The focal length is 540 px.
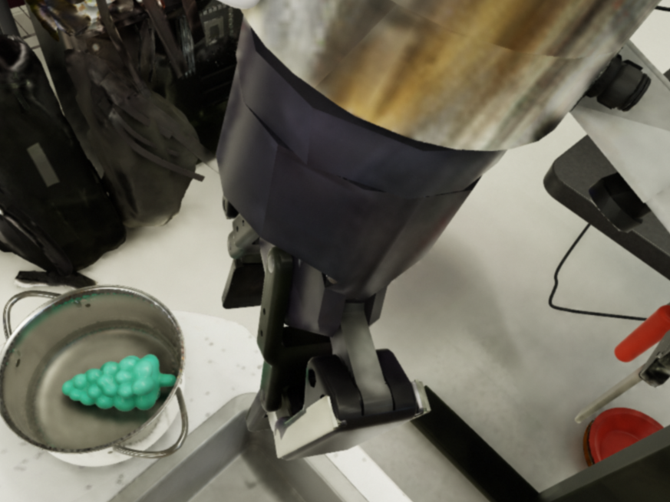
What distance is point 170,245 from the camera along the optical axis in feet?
3.948

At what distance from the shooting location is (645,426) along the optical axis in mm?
1056

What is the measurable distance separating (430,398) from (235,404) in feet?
2.188

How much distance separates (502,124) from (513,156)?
4.949 feet

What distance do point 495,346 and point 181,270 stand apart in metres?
0.690

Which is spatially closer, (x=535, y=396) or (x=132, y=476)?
(x=132, y=476)

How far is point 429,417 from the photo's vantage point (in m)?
1.012

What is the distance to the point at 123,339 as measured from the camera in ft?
1.509

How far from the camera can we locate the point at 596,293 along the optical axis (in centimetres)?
127.6

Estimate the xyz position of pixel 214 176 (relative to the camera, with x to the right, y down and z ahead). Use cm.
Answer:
(-30.0, -18.5, 134.0)

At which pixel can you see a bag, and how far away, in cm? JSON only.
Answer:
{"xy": [158, 164], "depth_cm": 101.2}

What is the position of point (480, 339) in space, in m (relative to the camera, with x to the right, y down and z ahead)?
(0.307, 0.187, 1.165)

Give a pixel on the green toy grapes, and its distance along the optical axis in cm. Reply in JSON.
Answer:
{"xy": [141, 387], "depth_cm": 40.1}

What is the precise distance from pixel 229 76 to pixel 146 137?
0.369 meters

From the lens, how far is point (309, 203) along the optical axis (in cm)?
13.1

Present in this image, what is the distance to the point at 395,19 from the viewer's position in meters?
0.087

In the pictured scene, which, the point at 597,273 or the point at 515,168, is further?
the point at 515,168

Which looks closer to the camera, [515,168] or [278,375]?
[278,375]

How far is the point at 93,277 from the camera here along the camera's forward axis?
3.710 ft
